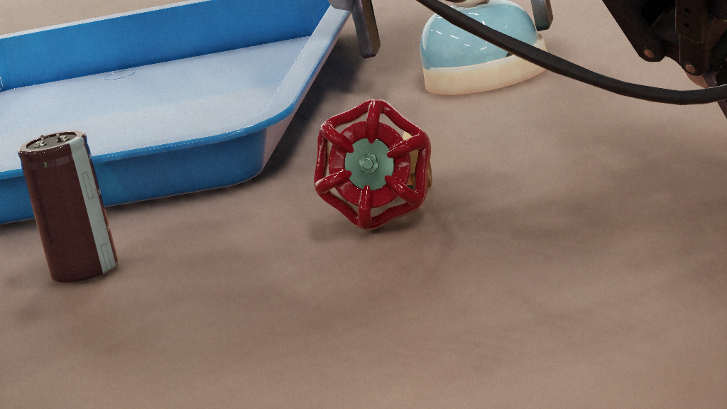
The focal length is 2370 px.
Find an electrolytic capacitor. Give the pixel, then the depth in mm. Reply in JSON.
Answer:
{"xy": [50, 189], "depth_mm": 1011}

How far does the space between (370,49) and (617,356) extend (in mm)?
442

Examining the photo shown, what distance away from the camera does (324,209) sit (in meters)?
1.052

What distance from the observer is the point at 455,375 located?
0.823 metres

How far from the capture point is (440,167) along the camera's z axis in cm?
107.5

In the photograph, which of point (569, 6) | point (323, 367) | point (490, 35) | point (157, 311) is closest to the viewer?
point (490, 35)

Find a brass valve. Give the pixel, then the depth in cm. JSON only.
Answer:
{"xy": [379, 160], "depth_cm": 99.6}

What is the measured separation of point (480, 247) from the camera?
37.53 inches

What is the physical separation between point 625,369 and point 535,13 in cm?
43.5

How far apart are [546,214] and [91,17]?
2.281 feet

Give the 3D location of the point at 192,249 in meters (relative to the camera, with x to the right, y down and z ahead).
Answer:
(-0.075, 0.020, 1.036)

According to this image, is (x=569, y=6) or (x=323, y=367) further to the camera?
(x=569, y=6)

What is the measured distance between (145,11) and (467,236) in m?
0.491

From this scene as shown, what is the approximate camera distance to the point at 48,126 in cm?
130.7

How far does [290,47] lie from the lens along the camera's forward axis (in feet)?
4.491

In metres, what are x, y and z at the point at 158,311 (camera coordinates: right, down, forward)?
(-0.083, 0.043, 0.963)

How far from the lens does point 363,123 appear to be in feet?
3.268

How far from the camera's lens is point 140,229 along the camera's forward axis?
1083 mm

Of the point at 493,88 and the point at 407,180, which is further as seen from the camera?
the point at 493,88
